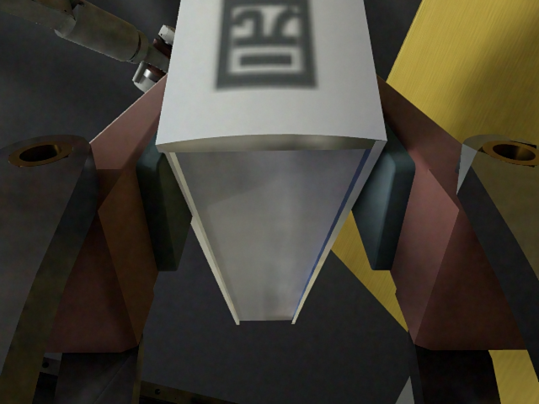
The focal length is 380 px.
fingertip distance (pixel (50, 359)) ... 42 cm
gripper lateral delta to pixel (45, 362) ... 23 cm left
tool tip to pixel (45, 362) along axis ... 14 cm
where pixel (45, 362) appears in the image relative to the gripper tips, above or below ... below
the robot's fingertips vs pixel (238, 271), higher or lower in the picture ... higher
